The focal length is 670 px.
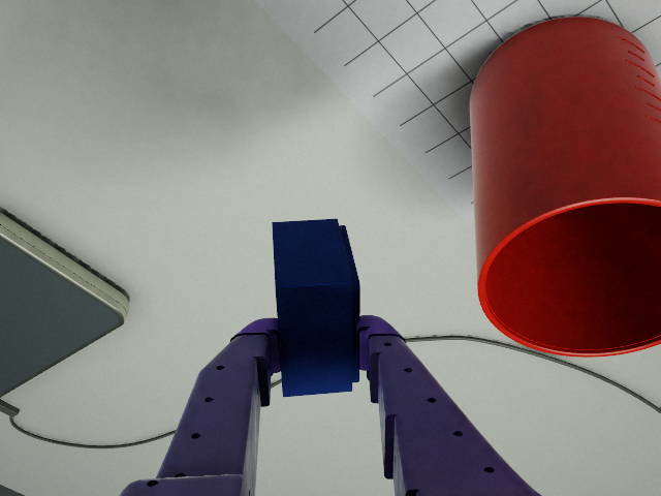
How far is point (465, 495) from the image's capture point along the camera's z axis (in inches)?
4.03

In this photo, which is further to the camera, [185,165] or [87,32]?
[185,165]

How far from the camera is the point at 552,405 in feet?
1.325

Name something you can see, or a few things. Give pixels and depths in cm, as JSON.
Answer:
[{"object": "blue block", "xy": [329, 339], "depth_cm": 15.4}]

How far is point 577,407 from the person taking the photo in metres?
0.402

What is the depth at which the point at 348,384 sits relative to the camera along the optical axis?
0.530ft

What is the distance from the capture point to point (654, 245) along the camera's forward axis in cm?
22.0

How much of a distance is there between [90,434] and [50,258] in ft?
0.705

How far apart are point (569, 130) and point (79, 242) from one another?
0.838 ft

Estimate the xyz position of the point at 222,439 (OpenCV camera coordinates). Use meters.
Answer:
(-0.019, 0.034, 0.118)

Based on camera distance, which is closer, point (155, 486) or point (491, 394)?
point (155, 486)

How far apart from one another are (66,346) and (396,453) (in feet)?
1.035

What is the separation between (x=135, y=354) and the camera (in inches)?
16.43

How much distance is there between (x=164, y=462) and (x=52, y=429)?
0.441m

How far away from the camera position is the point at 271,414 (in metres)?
0.451

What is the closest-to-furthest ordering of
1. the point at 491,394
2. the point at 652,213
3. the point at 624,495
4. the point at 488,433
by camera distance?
1. the point at 652,213
2. the point at 491,394
3. the point at 488,433
4. the point at 624,495

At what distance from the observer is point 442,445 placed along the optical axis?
115 mm

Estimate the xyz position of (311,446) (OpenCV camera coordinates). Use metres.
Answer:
(-0.014, 0.141, 0.477)
